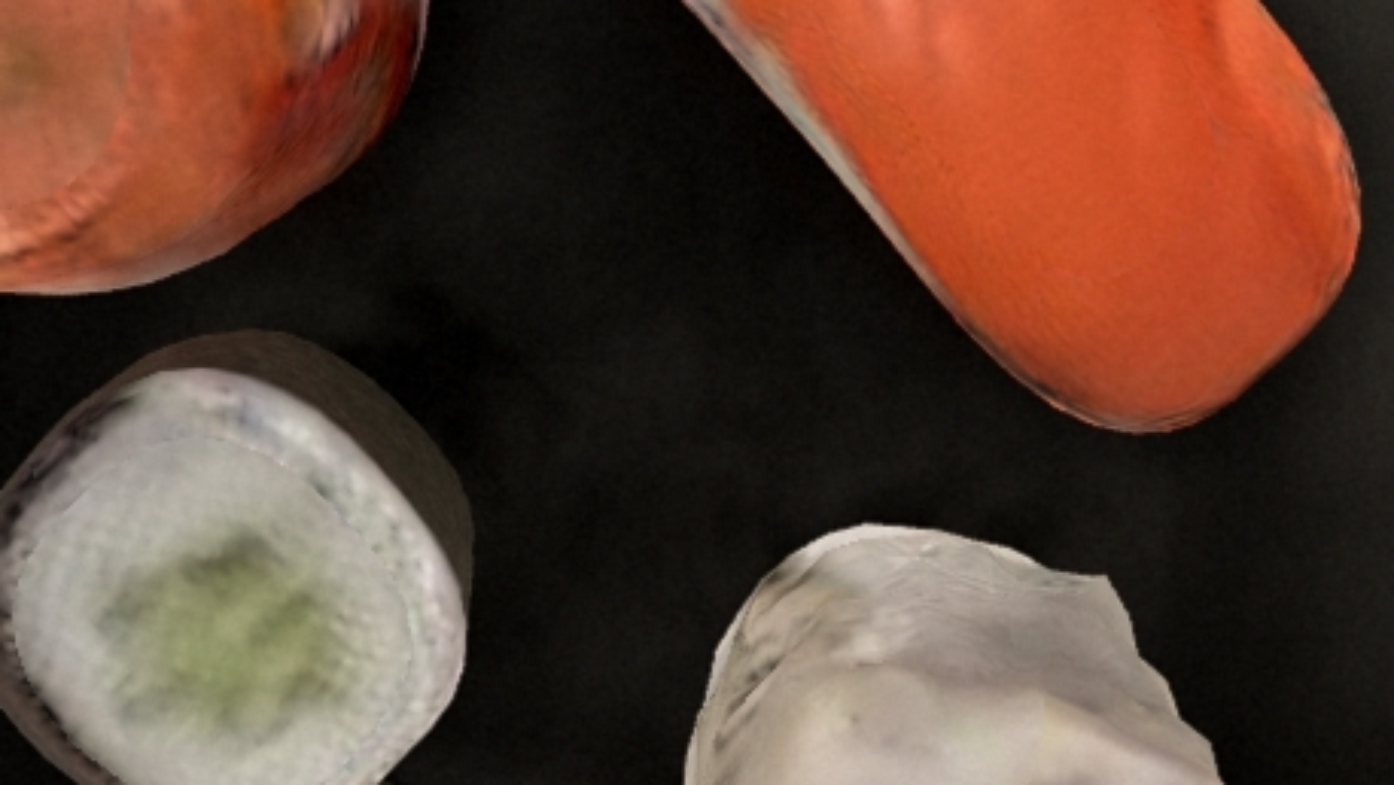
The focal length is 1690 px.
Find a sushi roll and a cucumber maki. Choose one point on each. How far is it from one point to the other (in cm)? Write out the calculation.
Sushi roll: pixel (908, 719), depth ≈ 10.2 cm
Cucumber maki: pixel (302, 655), depth ≈ 10.3 cm
Offset across the image ≈ 3.7 cm
Depth offset = 10.3 - 10.2 = 0.1 cm
Total distance = sqrt(offset across the image^2 + depth offset^2) = sqrt(3.7^2 + 0.1^2) = 3.7 cm
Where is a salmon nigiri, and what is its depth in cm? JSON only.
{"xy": [1215, 187], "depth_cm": 10.1}
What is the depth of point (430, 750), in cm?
14.7
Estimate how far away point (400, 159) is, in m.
0.124
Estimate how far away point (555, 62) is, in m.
0.120
